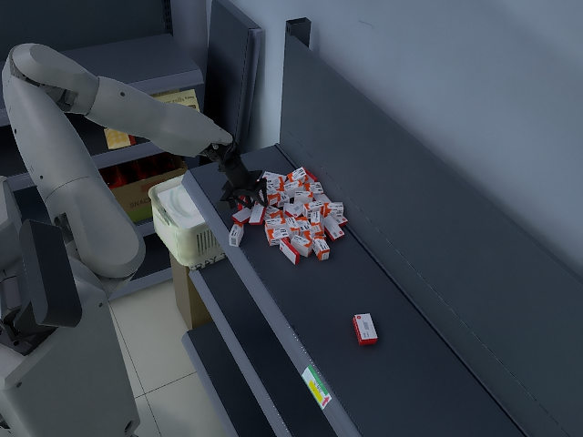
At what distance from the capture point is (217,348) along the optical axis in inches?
83.35

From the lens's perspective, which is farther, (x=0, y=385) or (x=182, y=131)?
(x=182, y=131)

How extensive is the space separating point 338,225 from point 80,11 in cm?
115.4

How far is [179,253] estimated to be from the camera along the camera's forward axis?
1.875 meters

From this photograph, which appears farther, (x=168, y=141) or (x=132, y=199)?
(x=132, y=199)

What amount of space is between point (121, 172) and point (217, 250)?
20.45 inches

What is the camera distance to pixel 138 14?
1.929m

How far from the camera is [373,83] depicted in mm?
1391

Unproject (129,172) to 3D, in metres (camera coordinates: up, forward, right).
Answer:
(0.178, 2.092, -0.625)

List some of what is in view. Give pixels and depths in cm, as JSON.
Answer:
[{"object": "plastic basket", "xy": [178, 244], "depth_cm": 184.6}]

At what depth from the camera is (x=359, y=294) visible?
52.29 inches

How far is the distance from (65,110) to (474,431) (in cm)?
107.9

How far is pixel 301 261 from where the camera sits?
1395 mm

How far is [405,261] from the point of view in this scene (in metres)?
1.311

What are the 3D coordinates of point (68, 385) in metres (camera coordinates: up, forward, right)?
(-0.248, 0.804, -0.331)

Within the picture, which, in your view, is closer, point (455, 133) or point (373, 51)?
point (455, 133)

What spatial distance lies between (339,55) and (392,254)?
56.7 cm

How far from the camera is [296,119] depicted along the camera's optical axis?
1.602 m
